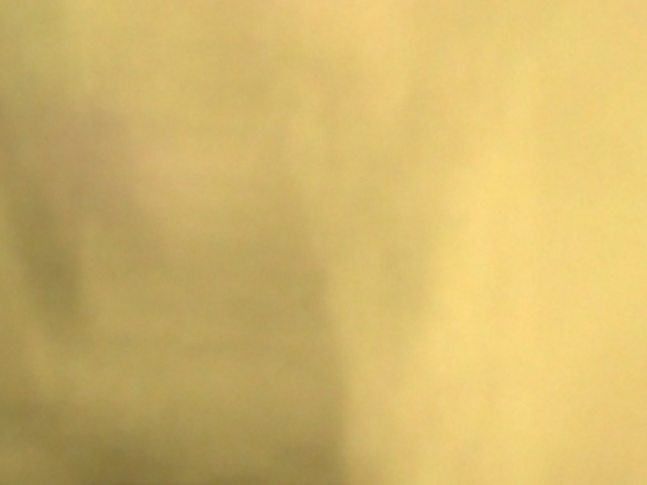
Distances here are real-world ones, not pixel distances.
How far is the spot at (95,213) from the spot at (412,143)?
=> 2.6 cm.
How far is the spot at (377,412) from the spot at (364,55)?
=> 3.3 cm.
How far is the spot at (178,23) from the spot at (173,236)?
=> 1.8 cm.
Range to the spot at (173,236)?
=> 11.1 cm.
